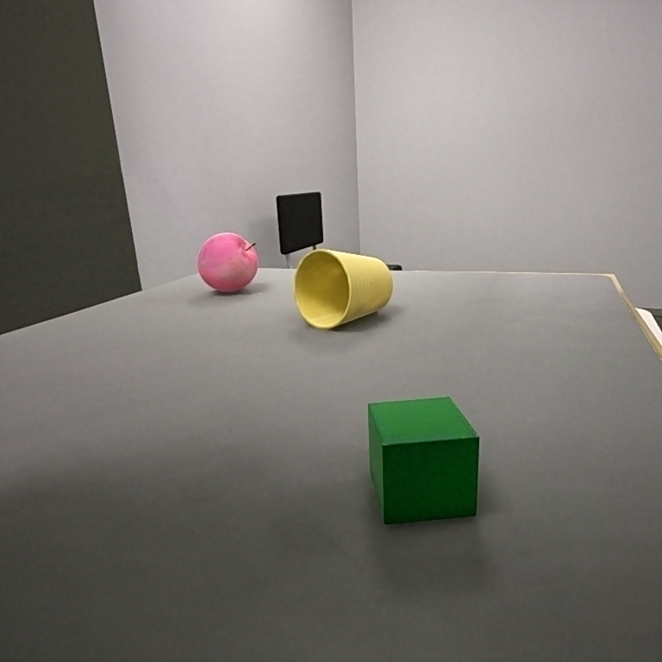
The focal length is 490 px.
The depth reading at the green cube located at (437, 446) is 19 centimeters.
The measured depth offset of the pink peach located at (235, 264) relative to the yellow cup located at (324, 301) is 11 centimeters.
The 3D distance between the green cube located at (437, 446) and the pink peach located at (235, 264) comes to 48 centimeters.
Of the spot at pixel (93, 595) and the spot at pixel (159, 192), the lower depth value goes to the spot at pixel (93, 595).
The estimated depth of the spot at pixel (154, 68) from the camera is 172 centimeters.
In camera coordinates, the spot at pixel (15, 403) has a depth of 34 centimeters.
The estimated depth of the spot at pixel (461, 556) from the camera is 18 centimeters.
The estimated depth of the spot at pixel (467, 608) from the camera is 16 centimeters.
